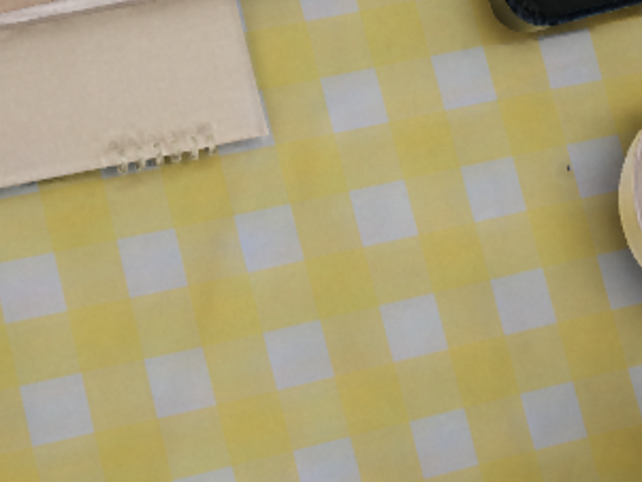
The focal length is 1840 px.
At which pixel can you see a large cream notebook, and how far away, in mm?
(3,99), 800 mm

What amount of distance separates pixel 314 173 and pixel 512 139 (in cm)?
9.9

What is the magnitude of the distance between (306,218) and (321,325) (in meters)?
0.049

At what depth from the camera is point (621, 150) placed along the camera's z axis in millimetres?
882

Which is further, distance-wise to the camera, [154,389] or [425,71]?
[425,71]

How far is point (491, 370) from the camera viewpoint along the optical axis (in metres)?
0.846

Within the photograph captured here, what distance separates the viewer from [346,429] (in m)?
0.824

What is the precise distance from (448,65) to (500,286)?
0.353ft

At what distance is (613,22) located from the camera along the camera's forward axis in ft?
2.927

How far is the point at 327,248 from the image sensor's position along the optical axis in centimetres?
83.6

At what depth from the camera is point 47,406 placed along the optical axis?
791 mm

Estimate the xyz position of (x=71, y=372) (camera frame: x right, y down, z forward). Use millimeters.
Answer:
(-108, 57, 796)

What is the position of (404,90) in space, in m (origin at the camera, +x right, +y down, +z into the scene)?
(0.039, -0.070, 0.859)

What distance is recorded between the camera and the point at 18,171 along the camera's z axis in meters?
0.794

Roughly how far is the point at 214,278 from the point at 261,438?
0.074 m

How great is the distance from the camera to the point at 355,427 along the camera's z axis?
82.5cm
